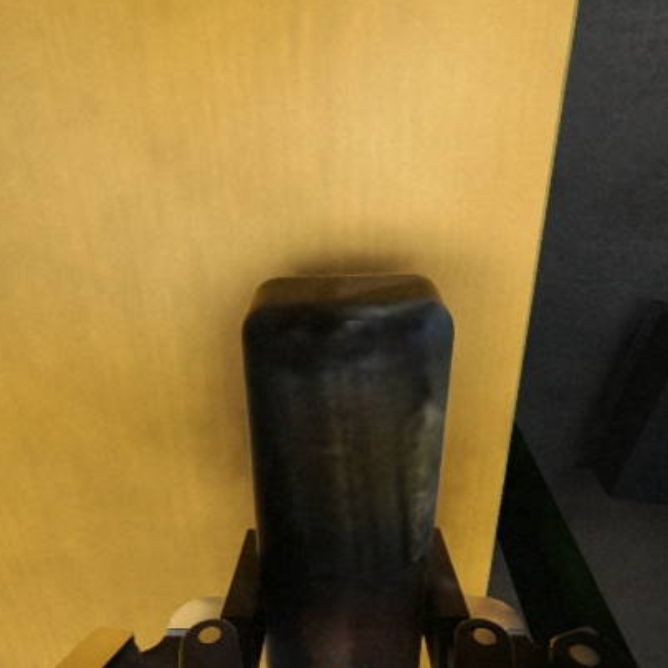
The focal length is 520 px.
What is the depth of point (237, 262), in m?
0.131
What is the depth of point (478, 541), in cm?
17.0
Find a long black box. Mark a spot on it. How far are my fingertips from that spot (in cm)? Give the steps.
Where the fingertips would meet: at (342, 557), depth ~ 15.6 cm
Long black box: at (372, 425), depth ~ 10.9 cm
Forward = object depth - fingertip depth = 10.9 - 15.6 = -4.7 cm
Right of the fingertips ~ 0.6 cm
Down from the fingertips ~ -5.3 cm
Distance = sqrt(forward**2 + right**2 + down**2) = sqrt((-4.7)**2 + 0.6**2 + (-5.3)**2) = 7.1 cm
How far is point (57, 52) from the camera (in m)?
0.112
